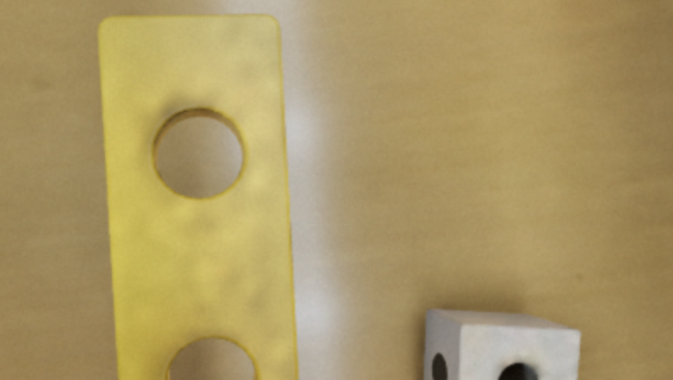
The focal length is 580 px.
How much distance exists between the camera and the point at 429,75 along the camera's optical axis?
181mm

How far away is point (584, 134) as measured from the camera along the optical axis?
19.0 cm

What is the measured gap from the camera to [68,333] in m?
0.154

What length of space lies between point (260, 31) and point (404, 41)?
0.109 meters

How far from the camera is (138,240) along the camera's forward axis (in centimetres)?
7.1

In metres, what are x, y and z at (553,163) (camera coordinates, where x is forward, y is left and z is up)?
(0.188, -0.061, 0.007)

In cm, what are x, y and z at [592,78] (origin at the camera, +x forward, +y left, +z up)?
(19.1, -7.2, 3.1)

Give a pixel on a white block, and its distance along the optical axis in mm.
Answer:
[522,357], 157 mm

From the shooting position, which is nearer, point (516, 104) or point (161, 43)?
point (161, 43)

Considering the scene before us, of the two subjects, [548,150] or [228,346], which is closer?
[228,346]

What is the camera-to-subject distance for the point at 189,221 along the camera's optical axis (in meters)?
0.072

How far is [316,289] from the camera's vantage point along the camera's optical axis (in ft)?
0.561

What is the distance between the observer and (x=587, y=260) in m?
0.189

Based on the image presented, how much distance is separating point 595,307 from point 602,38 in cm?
7.9

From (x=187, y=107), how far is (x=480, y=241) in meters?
0.127

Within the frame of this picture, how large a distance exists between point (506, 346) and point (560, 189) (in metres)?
0.056

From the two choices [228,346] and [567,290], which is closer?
[228,346]

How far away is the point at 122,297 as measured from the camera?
70 mm
